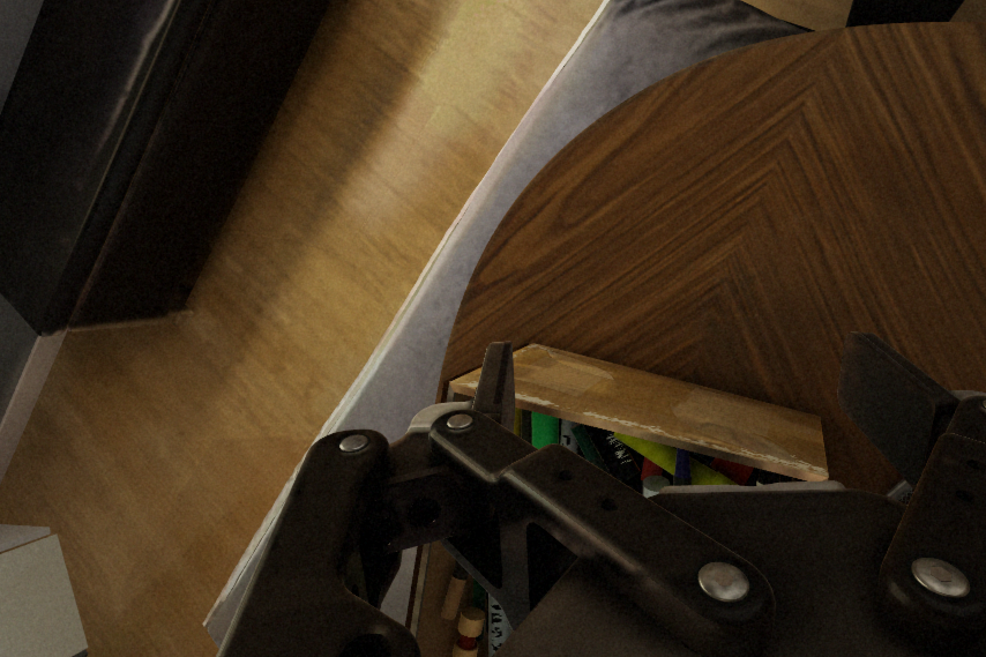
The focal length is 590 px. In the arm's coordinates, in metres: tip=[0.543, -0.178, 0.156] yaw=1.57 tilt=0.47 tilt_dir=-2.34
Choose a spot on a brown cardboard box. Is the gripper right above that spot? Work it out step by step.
Brown cardboard box: at (632, 390)
Where the gripper would land: (727, 305)
Gap right in the picture ≈ -0.051 m
Gap up in the picture ≈ -0.046 m
Picture right, in the arm's axes = (cos(yaw), sin(yaw)) = (cos(1.57), sin(1.57)) = (0.001, 1.000)
Picture up, in the arm's axes = (-sin(yaw), cos(yaw)) = (-1.000, 0.001)
Move = gap right × picture right + gap up × picture up = -0.051 × (0.001, 1.000) + (-0.046) × (-1.000, 0.001) = (0.046, -0.051) m
Goal = tip + move = (0.543, -0.178) + (0.046, -0.051) = (0.589, -0.229) m
Length of the move = √(0.046² + (-0.051)²) = 0.069 m
Lined up (within 0.02 m)? 0.069 ≥ 0.02, so no
